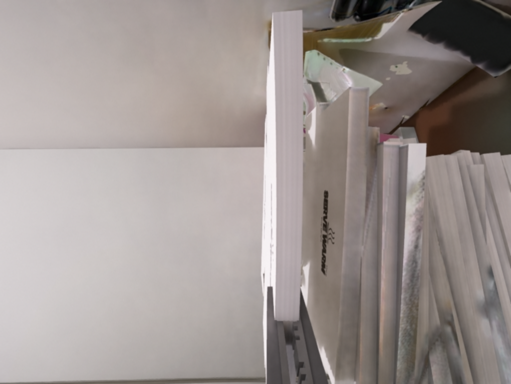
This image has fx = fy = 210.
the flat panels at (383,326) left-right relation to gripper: Right
